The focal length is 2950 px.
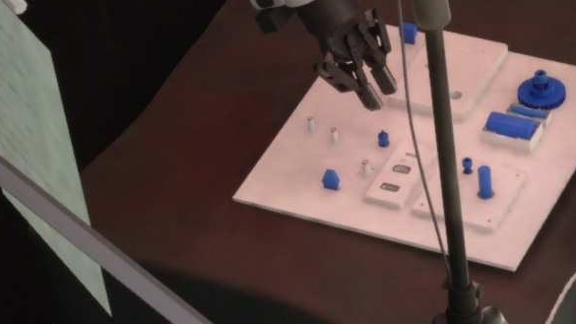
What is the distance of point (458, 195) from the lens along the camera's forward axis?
10.508 feet

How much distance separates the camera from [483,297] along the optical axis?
11.676 ft

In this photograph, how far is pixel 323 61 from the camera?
3644 mm

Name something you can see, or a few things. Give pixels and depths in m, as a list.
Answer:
- light stand [429,12]: 3.059 m
- large blue cylinder [496,121]: 3.732 m
- blue peg [484,191]: 3.649 m

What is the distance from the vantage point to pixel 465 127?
3777 mm

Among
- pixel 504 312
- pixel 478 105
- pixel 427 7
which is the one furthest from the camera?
pixel 478 105

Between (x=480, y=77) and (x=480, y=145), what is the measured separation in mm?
121

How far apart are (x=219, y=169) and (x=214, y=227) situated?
0.368ft

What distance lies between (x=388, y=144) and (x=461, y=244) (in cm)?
54.2

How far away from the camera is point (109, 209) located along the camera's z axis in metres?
3.727

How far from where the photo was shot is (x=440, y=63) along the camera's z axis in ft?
10.188

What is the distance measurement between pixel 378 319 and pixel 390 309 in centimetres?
2.2

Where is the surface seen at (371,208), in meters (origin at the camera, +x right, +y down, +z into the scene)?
(0.104, 0.058, 3.676)

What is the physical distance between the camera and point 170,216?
12.163ft

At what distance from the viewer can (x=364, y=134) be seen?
3786 millimetres

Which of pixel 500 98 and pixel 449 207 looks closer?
pixel 449 207

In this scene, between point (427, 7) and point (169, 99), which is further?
point (169, 99)

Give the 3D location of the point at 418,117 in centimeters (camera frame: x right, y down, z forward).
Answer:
(16.9, -5.7, 380.0)
